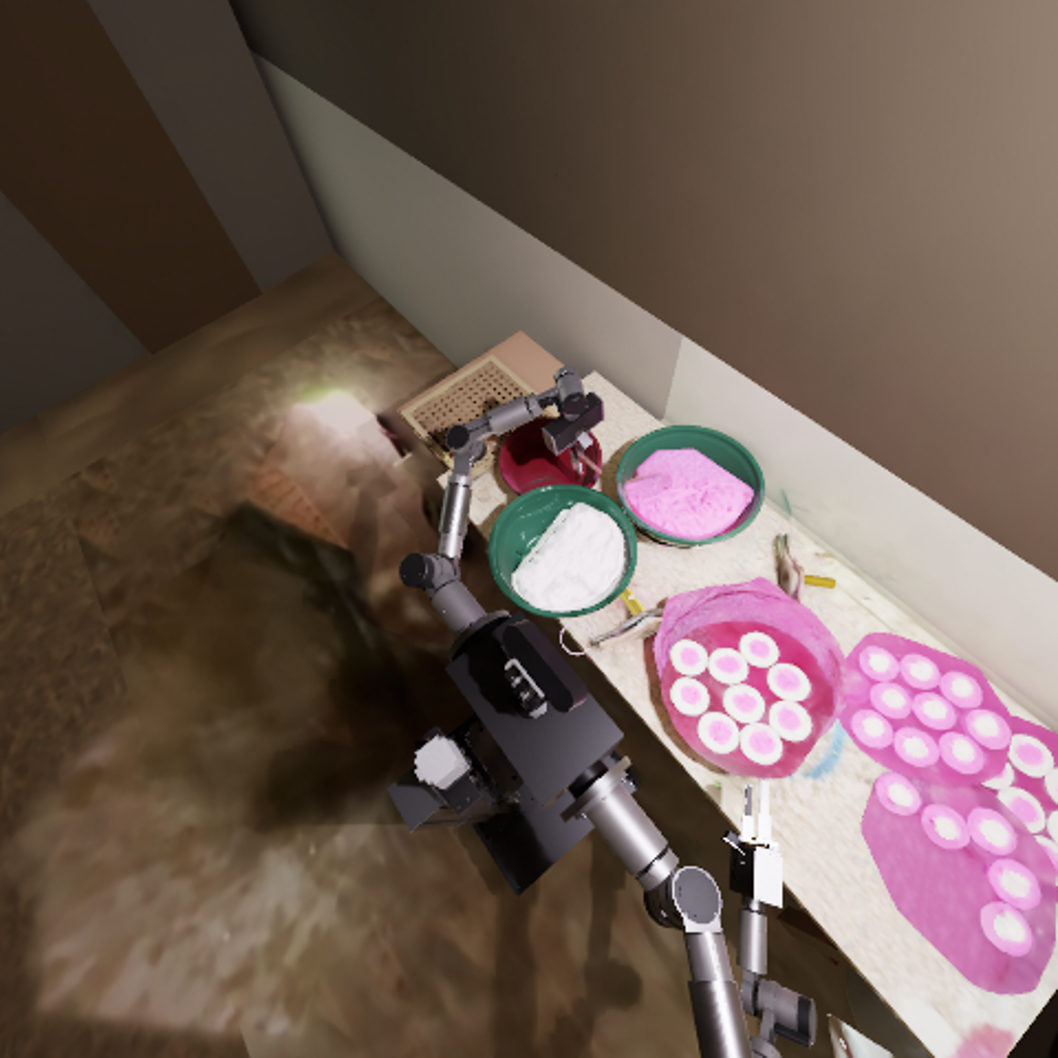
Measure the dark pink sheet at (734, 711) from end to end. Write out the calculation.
True span ≈ 35.2 cm
Opposite edges: (707, 760), (781, 630)
Apparent span = √((781 − 707)² + (760 − 630)²) = 150 px
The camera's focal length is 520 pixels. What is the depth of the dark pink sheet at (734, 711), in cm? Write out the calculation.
Depth = focal length × true span / apparent span = 520 × 35.2 / 150 = 122.0 cm
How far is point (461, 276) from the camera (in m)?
2.282
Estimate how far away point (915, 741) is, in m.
1.147
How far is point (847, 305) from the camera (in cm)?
97.6
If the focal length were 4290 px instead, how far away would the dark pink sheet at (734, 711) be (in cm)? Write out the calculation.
Depth = focal length × true span / apparent span = 4290 × 35.2 / 150 = 1006.7 cm
